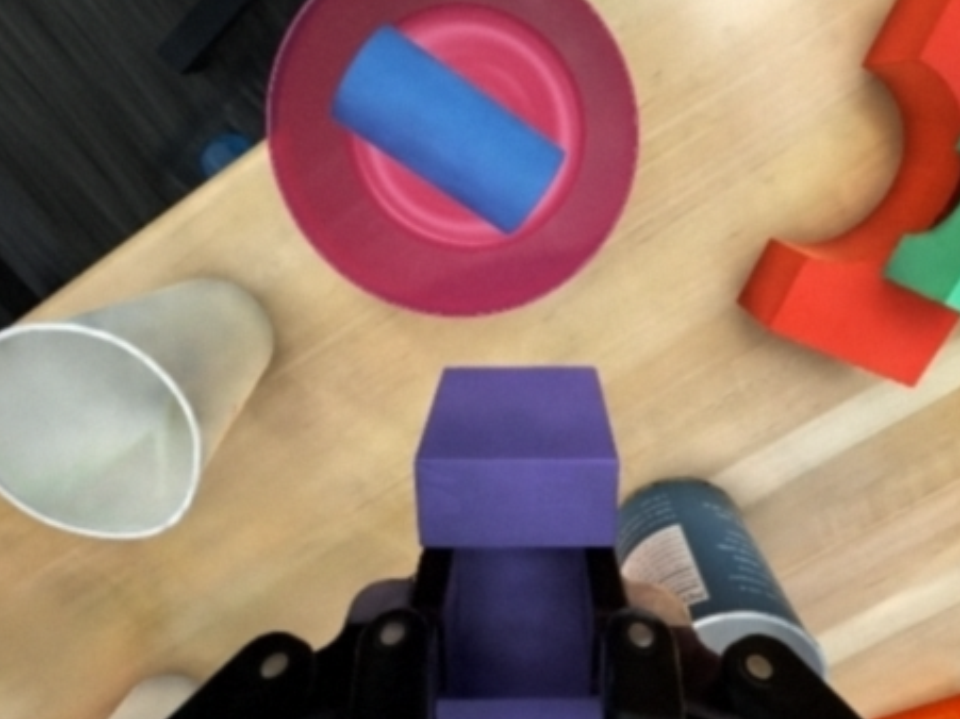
[request] What three-part shift, in the hand's frame, reaches the red arch block seen at (x=950, y=18) in millimetres? Return JSON. Count right and down and forward as positive.
[reply] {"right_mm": 157, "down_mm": -131, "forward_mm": 107}
[request] How far do I need to slide sideways to line up with the blue block seen at (x=501, y=175) in millimetres? Return JSON. Count right as positive.
[reply] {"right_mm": -7}
[request] Need the left-right offset of the empty white cup seen at (x=135, y=409) wrt the fingertips. (in millimetres) Return JSON. Use signs: + is right.
[reply] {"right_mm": -167}
[request] vertical offset, wrist-cam image, gripper line to the blue block seen at (x=501, y=175)
(in millimetres) Return JSON. Positive means down.
[reply] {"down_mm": -78}
[request] For this image, determine the depth of the empty white cup seen at (x=135, y=409). (in millimetres) Return JSON.
[reply] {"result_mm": 251}
[request] remaining fingertip advance to the blue block seen at (x=501, y=175) in millimetres? Return JSON.
[reply] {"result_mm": 76}
